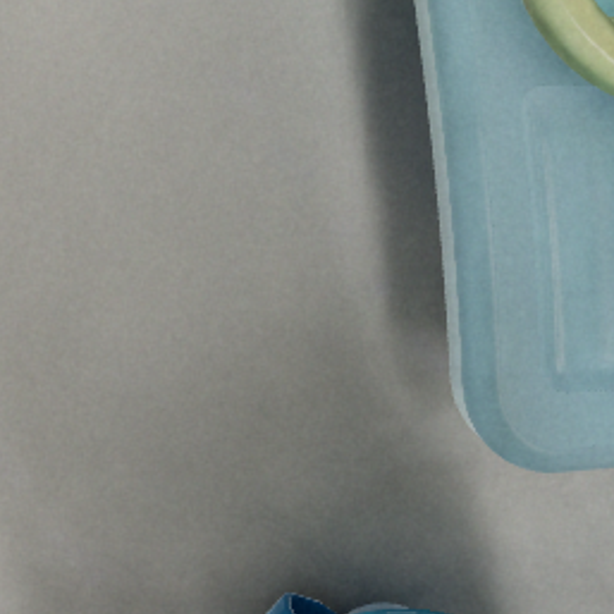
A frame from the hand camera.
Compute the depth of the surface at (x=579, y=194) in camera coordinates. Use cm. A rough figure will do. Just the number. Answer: 13
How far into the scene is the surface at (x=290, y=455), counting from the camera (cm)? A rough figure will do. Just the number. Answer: 24
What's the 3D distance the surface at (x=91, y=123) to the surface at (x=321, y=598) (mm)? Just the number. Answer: 179
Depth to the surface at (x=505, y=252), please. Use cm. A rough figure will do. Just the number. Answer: 13
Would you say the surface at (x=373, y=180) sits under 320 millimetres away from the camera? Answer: yes
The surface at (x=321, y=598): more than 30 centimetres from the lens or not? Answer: no
